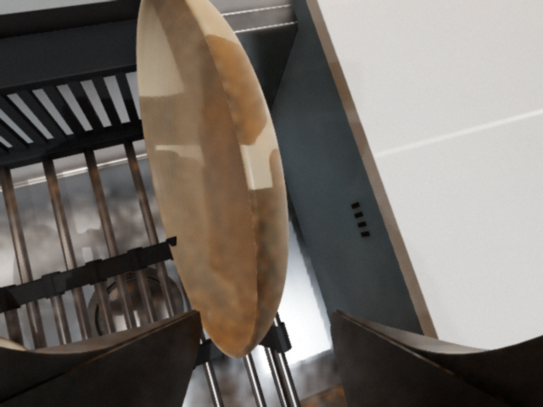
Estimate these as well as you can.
Prompt: Looking at this photo, what's the depth of the plate at (197,203)?
Response: About 232 millimeters.

Prompt: Looking at this photo, what's the depth of the black dish rack at (47,71)?
Response: About 209 millimeters.

Prompt: Looking at this photo, what's the depth of point (72,170)?
Response: About 385 millimeters.

Prompt: Looking at this photo, what's the depth of point (433,305)?
Response: About 187 millimeters.

Prompt: Looking at this photo, what's the depth of point (517,182)?
Response: About 212 millimeters.

Prompt: Looking at this photo, what's the depth of point (185,20)?
Response: About 154 millimeters.

Prompt: 200 millimeters — is point (296,13) closer than that to the camera? True or false?
Response: False.

Prompt: What depth would a depth sensor at the camera report for point (399,298)?
Response: About 219 millimeters.

